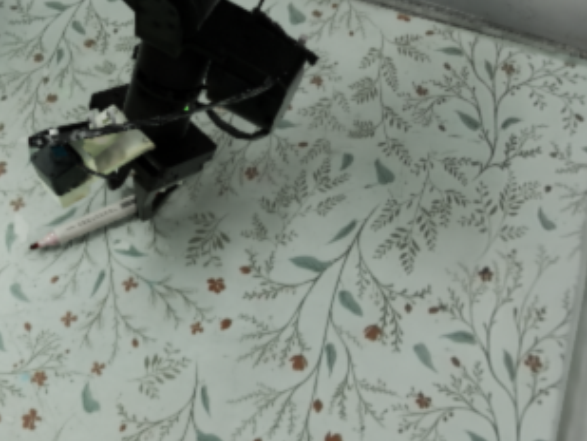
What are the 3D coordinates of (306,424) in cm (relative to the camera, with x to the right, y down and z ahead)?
(1.1, 17.5, 62.2)

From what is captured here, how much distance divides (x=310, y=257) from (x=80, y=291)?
21.7 centimetres

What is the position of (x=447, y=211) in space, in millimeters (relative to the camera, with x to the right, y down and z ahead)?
(153, -8, 737)

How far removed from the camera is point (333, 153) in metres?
0.760

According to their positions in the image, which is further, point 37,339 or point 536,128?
point 536,128

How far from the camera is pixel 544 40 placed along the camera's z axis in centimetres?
91.9

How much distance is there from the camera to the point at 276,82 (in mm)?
539

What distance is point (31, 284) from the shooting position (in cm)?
66.2

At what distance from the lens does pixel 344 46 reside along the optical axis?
0.830 m

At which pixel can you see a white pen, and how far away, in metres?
[116, 213], 0.689 metres

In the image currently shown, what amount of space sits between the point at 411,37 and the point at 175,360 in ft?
1.496

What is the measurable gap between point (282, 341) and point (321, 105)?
10.59 inches

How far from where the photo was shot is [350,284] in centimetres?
69.0

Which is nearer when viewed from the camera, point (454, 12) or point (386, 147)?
point (386, 147)

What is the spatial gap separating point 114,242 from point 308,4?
36.7 centimetres

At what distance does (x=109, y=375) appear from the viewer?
62.8 centimetres

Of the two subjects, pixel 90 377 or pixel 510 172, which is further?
pixel 510 172

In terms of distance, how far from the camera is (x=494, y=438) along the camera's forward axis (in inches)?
24.83
